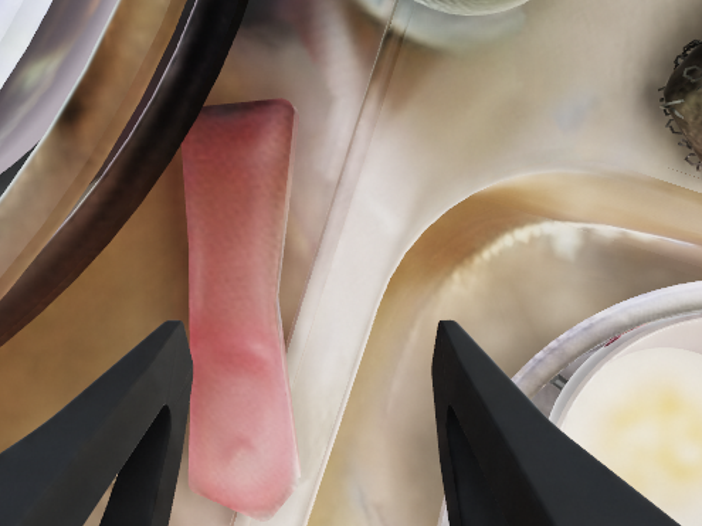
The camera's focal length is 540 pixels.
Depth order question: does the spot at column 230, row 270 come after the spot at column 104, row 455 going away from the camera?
yes
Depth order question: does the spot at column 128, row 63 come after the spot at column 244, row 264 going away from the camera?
no
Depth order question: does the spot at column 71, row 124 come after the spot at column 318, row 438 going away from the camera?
no
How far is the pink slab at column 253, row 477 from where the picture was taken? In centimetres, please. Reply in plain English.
Estimated at 17.3 cm.
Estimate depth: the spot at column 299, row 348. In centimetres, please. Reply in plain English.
The camera is 17.7 cm from the spot at column 299, row 348.
